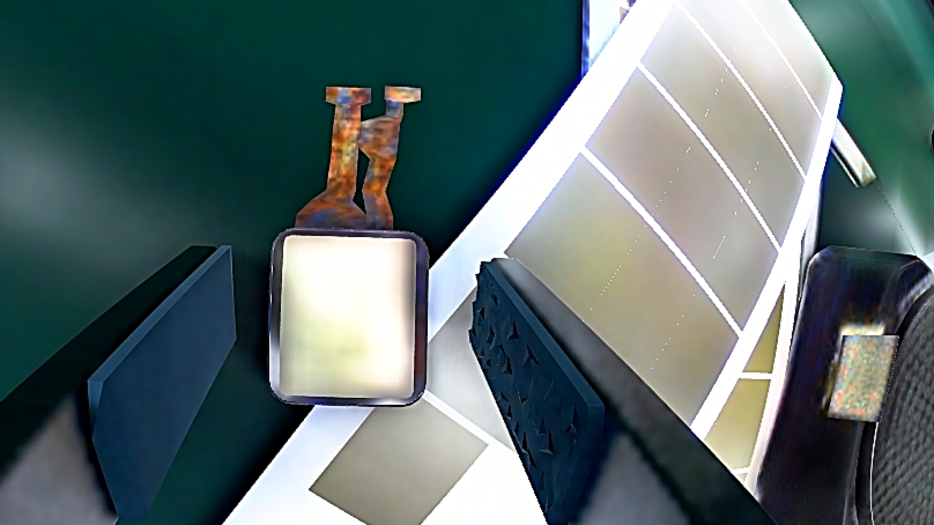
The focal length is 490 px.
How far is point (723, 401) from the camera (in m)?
0.128
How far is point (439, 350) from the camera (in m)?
0.108
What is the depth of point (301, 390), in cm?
10.0
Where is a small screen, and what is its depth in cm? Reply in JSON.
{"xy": [343, 276], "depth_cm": 10.3}
